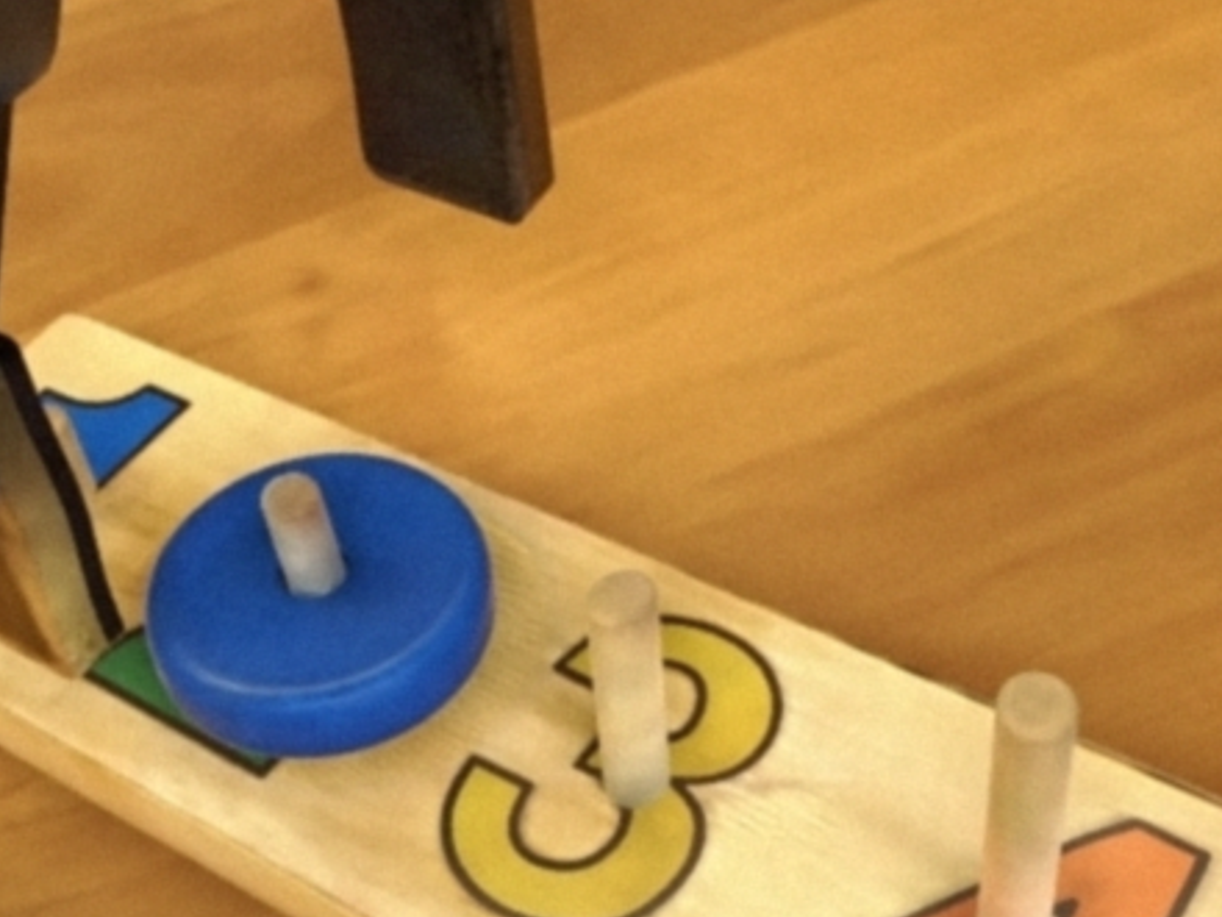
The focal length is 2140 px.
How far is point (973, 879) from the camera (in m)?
0.20
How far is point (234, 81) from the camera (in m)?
0.34
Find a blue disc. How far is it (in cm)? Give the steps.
Position in the image: (212, 621)
Opposite edges: (156, 661), (488, 550)
Size in the image = √((488 - 156)² + (661 - 550)²) = 350 px
Actual size ≈ 3.7 cm
Depth = focal length · actual size / size in the image = 2140 · 3.7 / 350 = 22.6 cm
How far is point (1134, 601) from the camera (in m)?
0.24
